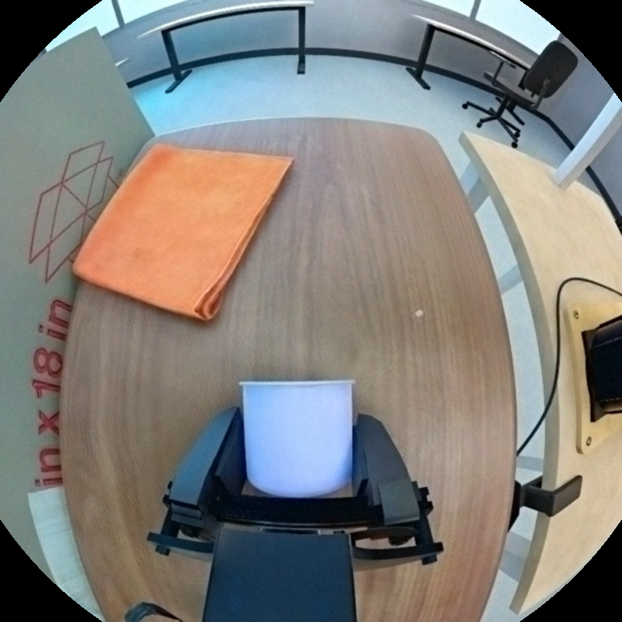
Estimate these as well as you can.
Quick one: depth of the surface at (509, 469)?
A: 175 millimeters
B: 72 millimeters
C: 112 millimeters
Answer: C
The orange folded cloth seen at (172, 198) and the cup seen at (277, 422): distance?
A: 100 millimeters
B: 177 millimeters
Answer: B
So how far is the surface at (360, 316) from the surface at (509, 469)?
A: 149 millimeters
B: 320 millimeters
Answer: A
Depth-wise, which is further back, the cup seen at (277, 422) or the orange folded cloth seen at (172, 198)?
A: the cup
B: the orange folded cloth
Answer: B
